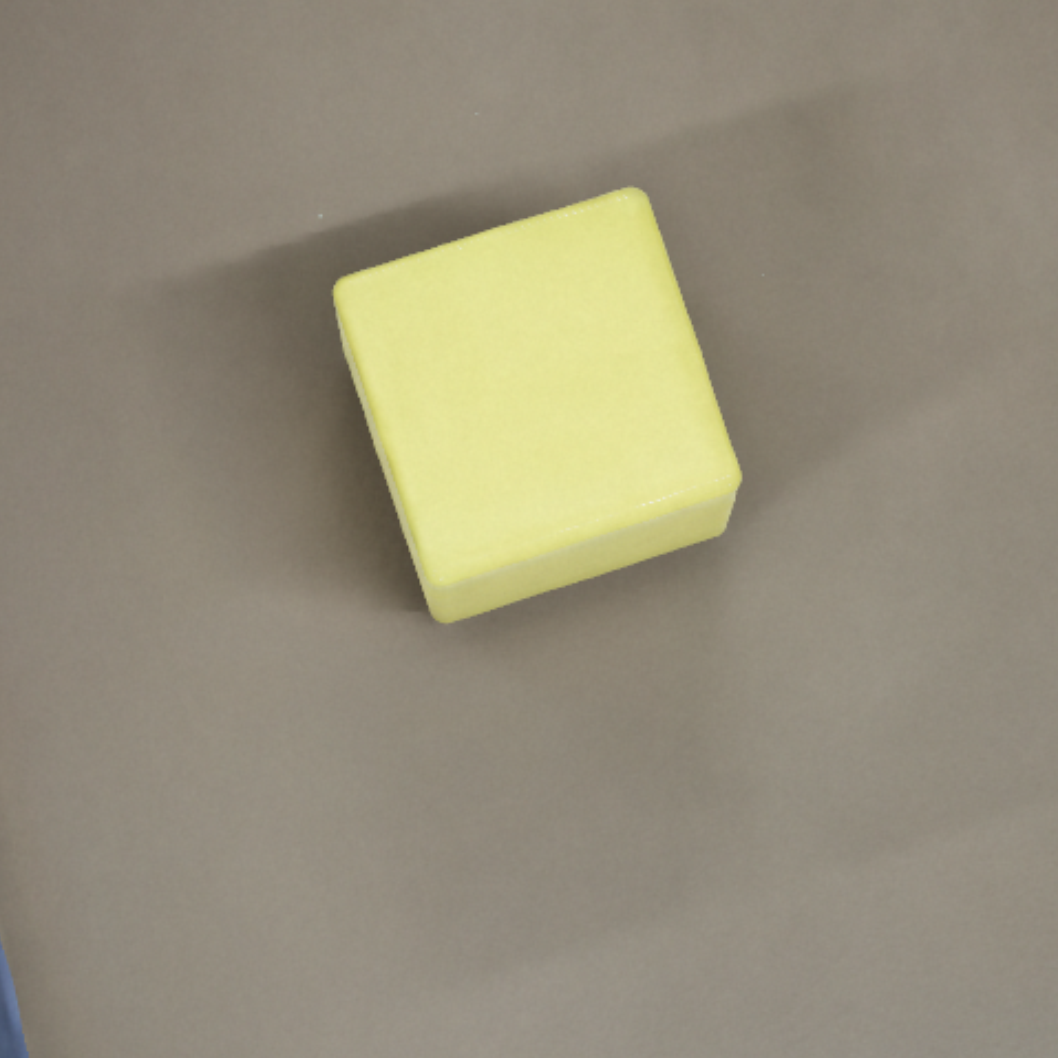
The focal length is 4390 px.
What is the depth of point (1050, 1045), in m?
0.697
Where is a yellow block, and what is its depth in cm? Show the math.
Position in the image: (524, 469)
Edge pixels: (378, 456), (699, 351)
Span in the image = sqrt((699 - 378)^2 + (456 - 351)^2) = 338 px
Actual span: about 5.1 cm
Depth = focal length * actual span / span in the image = 4390 * 5.1 / 338 = 66.2 cm
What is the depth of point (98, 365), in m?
0.701
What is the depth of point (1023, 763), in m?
0.702
